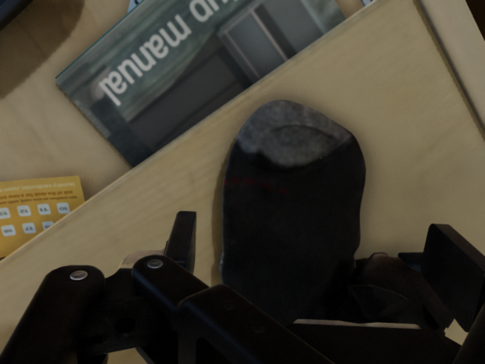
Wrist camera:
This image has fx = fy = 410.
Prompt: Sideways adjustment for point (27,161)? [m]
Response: That's 0.16m left.

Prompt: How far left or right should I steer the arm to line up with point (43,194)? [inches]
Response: Looks like 6in left.

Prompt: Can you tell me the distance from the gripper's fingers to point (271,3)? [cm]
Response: The gap is 13cm.

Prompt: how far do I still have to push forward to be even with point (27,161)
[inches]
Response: That'd be 4in.

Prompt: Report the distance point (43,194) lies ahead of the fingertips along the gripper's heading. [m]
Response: Point (43,194) is 0.09m ahead.

